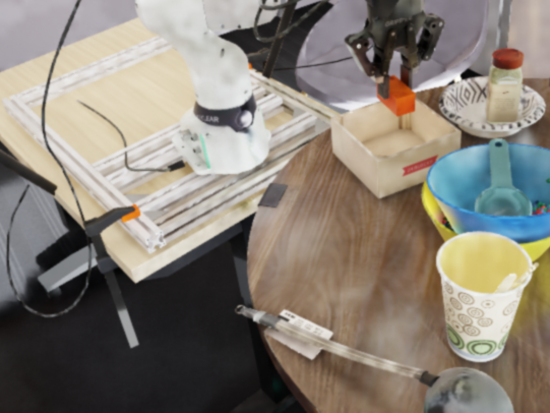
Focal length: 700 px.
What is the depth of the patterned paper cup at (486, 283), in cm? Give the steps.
Real size ~ 12.8 cm
Edge pixels: (479, 231), (498, 355)
Size in the image = sqrt((498 - 479)**2 + (355 - 231)**2) = 125 px
Distance from the camera = focal length * real size / size in the image = 700 * 12.8 / 125 = 71.7 cm
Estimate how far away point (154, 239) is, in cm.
128.6
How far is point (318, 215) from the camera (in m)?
0.929
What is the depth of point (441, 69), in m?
2.683
